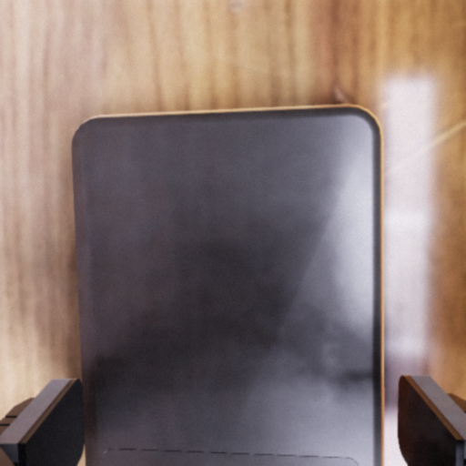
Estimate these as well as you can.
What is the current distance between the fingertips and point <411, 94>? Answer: 9.9 cm.
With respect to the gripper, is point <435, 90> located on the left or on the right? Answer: Right.
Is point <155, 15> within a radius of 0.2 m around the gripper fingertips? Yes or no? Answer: Yes.
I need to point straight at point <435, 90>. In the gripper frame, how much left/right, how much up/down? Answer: 5.4 cm to the right; 8.7 cm up.
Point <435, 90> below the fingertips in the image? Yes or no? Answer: No.
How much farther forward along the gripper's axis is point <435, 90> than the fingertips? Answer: 0.7 cm.
